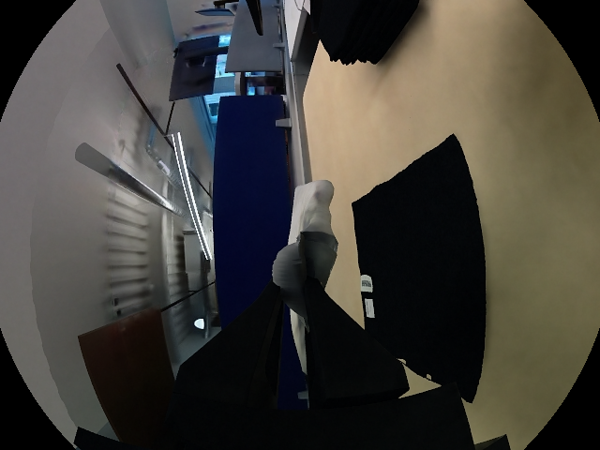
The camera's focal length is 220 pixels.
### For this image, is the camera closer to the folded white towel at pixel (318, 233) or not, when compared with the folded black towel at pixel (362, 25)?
yes

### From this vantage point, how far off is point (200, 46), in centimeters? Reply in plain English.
Point (200, 46) appears at a camera distance of 119.8 cm.

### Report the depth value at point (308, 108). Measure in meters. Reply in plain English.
Relative to the camera, point (308, 108) sits at a depth of 0.813 m.

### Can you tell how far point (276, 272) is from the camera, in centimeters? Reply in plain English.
The camera is separated from point (276, 272) by 8.9 cm.

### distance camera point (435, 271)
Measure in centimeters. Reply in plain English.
From the viewpoint of this photo, point (435, 271) is 23.3 cm away.

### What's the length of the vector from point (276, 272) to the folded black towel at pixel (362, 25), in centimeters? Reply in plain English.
The straight-line distance between point (276, 272) and the folded black towel at pixel (362, 25) is 33.9 cm.

